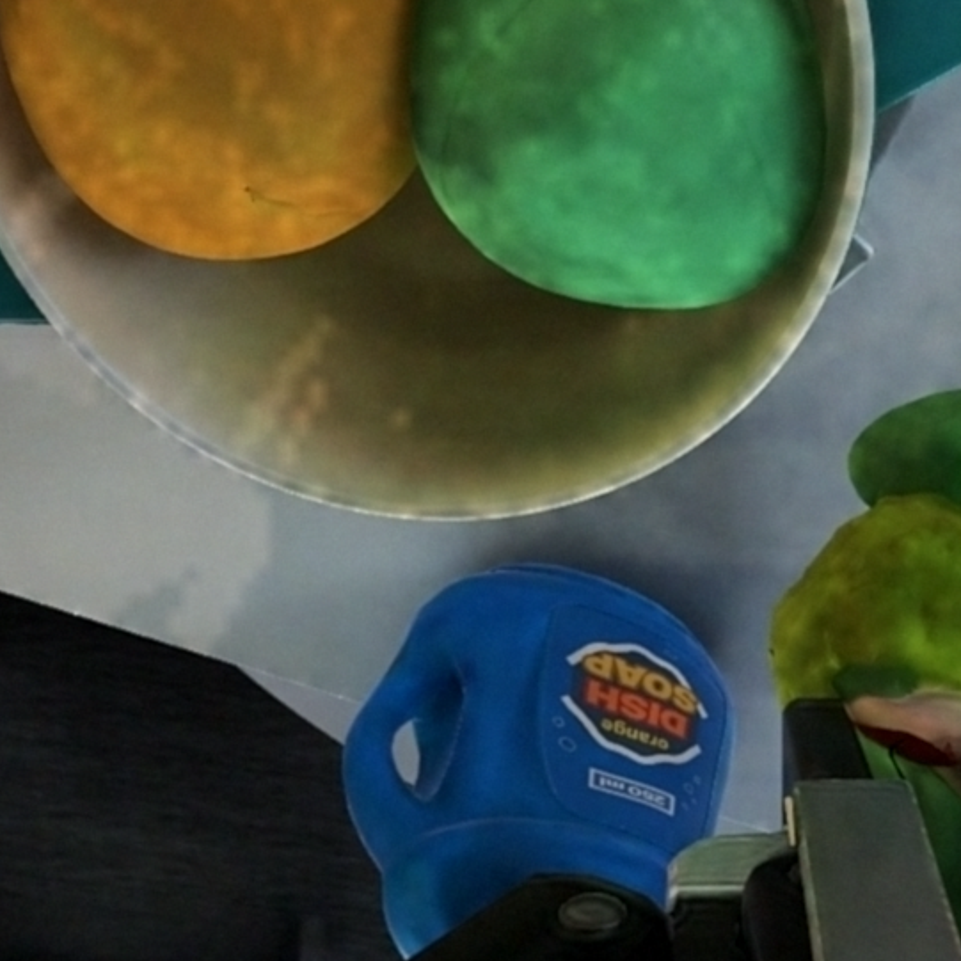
<question>Need depth of the green toy at pixel [578, 43] from the camera. Use centimeters.</question>
<answer>About 20.0 cm</answer>
<question>Find how much the green toy at pixel [578, 43] is above or below the end effector axis, per the wrist camera. Use centimeters.</question>
<answer>7.7 cm up</answer>
<question>side-to-side offset of the green toy at pixel [578, 43] from fingertips
Use centimeters.</question>
<answer>3.6 cm to the left</answer>
